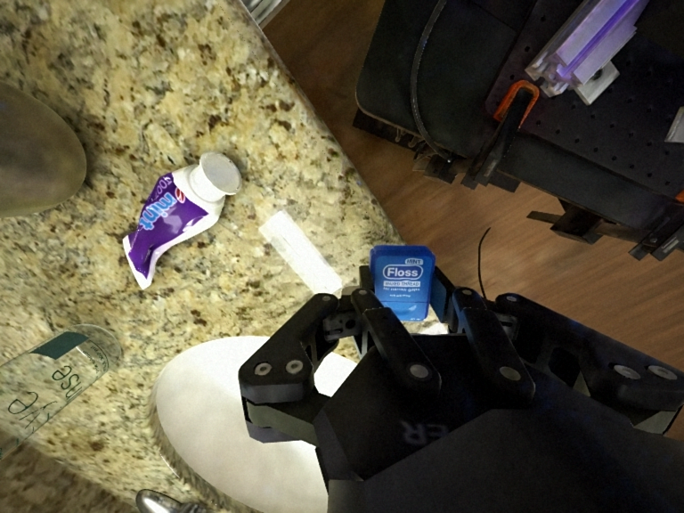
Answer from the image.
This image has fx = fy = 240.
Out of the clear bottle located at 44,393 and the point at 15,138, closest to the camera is the point at 15,138.
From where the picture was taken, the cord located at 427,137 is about 27.5 cm away.
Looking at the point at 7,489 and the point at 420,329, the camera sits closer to the point at 420,329.
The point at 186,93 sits 17.7 cm from the camera.
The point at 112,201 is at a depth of 20.6 cm.
